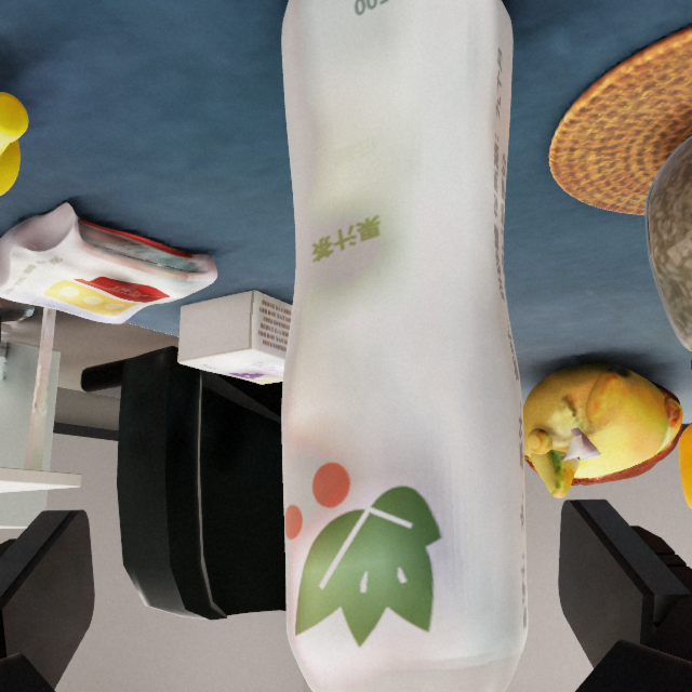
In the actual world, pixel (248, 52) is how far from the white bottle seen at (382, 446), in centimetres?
The actual distance between pixel (248, 52) and the white bottle seen at (382, 446) is close to 14.7 cm.

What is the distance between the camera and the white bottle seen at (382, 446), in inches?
The depth of the white bottle seen at (382, 446) is 6.8 in.

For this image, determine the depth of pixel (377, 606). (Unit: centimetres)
From the lens, pixel (377, 606) is about 16.5 cm away.

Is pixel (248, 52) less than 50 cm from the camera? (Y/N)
Y

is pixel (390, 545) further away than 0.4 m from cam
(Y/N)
N

